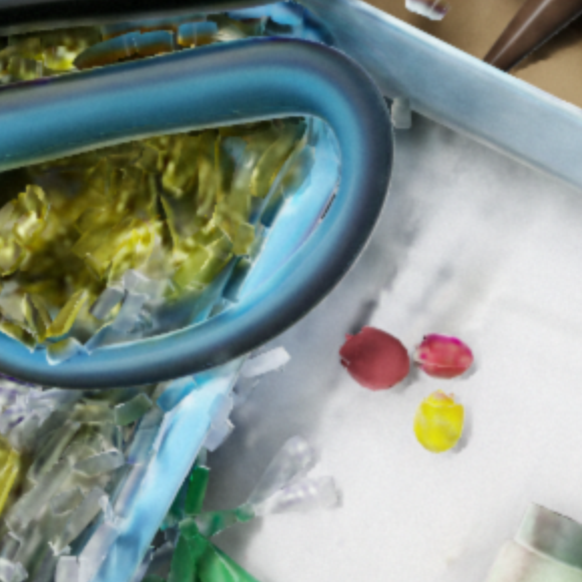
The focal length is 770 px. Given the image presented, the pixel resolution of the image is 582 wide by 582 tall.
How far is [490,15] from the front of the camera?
0.13 meters

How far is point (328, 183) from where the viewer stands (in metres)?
0.12

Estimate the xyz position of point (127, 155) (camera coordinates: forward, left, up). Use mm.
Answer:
(130, 27, 22)

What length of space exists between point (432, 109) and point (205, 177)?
4.1cm

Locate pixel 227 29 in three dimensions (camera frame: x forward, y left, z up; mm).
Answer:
(111, 9, 36)

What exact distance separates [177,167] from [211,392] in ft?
0.12

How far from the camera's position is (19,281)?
0.409 ft

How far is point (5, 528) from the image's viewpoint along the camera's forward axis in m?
0.12

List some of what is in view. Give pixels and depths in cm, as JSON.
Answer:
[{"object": "clear plastic bow", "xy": [289, 464], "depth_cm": 13.2}]

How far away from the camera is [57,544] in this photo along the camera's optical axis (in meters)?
0.10

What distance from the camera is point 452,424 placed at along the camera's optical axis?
128mm

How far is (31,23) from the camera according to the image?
108mm

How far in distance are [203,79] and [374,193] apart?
2.6 cm

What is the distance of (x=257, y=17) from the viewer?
112 mm
